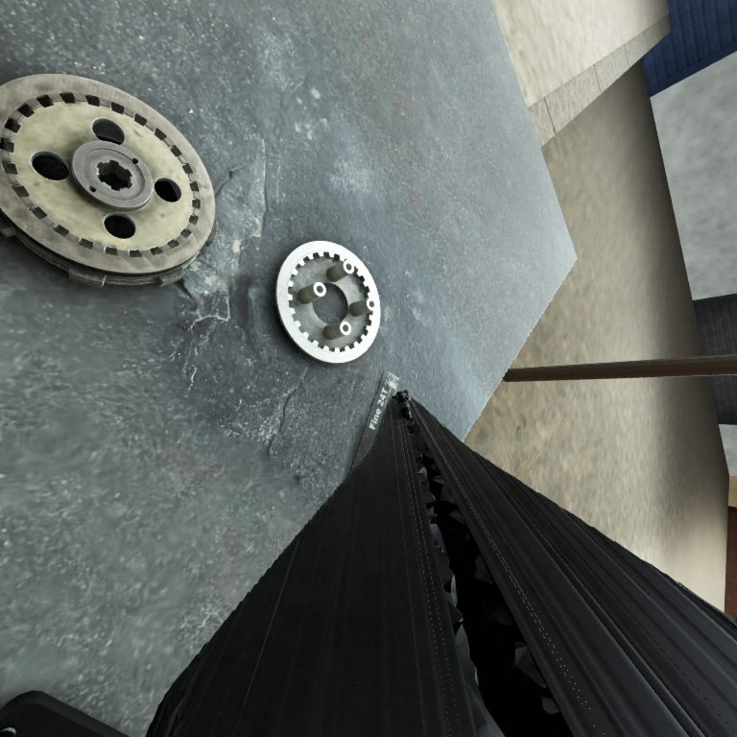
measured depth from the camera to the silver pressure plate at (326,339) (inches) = 12
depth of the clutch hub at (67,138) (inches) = 7
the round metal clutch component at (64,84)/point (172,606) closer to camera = round metal clutch component at (64,84)
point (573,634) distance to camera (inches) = 1
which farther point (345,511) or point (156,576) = point (156,576)
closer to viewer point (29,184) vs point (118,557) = point (29,184)
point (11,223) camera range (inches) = 7
